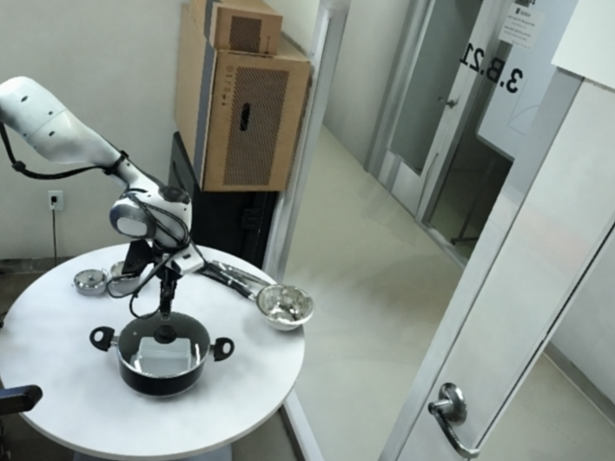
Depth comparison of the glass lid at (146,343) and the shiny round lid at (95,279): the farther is the shiny round lid.
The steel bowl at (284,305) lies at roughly six feet from the camera.
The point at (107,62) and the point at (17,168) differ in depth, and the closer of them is the point at (17,168).
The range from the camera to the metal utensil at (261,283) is six feet.
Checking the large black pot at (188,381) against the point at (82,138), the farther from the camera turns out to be the large black pot at (188,381).
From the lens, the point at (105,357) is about five feet away.
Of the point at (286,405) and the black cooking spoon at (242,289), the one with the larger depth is the point at (286,405).
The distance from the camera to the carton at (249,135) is six feet.
